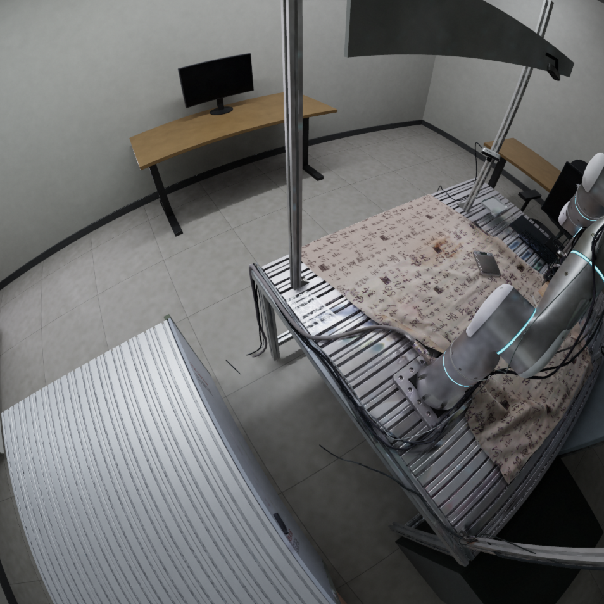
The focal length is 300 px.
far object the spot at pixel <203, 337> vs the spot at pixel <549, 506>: The spot at pixel <203, 337>.
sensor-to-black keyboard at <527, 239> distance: 121.0cm.
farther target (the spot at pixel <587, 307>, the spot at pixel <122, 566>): The spot at pixel <122, 566>.
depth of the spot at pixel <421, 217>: 127.0cm.
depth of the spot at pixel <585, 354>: 86.3cm.
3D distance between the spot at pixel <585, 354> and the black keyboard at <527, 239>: 64.6cm.
